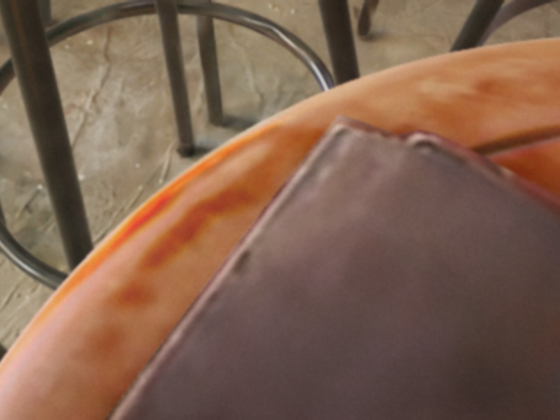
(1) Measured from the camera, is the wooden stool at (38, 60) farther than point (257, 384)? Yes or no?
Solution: yes
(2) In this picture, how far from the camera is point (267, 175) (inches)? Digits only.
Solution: 6.3
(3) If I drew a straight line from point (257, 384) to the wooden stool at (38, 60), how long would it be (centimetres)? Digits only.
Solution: 36.7
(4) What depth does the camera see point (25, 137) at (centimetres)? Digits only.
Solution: 112.5
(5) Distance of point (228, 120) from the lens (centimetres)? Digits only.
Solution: 115.2
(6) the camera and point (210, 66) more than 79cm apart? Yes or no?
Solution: yes
